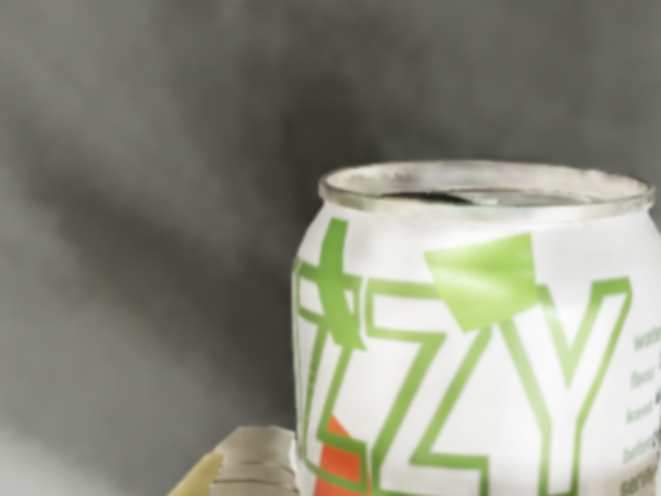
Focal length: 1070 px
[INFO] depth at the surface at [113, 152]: 24.7 cm
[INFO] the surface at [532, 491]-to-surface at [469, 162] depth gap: 4.6 cm
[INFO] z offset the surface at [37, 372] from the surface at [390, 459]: 9.8 cm
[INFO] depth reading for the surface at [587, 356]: 15.1 cm
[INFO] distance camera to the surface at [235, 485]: 16.2 cm
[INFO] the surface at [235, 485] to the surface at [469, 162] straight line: 7.6 cm
